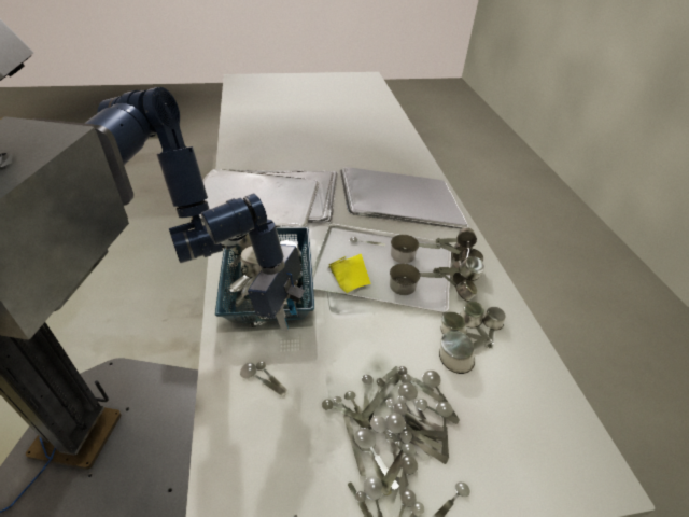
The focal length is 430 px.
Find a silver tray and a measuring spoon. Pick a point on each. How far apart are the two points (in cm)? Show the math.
Silver tray: pixel (418, 190), depth ≈ 164.2 cm
Measuring spoon: pixel (247, 374), depth ≈ 103.4 cm
Offset in the image plane ≈ 73.9 cm
Depth offset = 164.2 - 103.4 = 60.8 cm
Straight-line distance = sqrt(offset in the image plane^2 + depth offset^2) = sqrt(73.9^2 + 60.8^2) = 95.7 cm
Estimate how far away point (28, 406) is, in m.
1.003
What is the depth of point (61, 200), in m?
0.675
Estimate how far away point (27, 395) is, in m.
0.982
